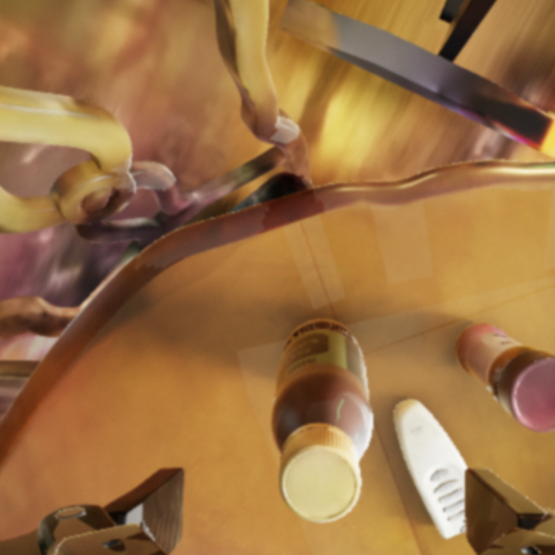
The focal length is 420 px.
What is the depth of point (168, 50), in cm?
104.8
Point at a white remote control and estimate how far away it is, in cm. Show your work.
Pixel: (439, 455)
Endpoints: (412, 476), (460, 454)
Apparent size = √((460 - 412)² + (476 - 454)²) = 53 px
Actual size ≈ 4.6 cm
Depth = focal length · actual size / apparent size = 420 · 4.6 / 53 = 36.5 cm
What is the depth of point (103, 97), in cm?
106.2
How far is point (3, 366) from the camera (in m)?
0.740
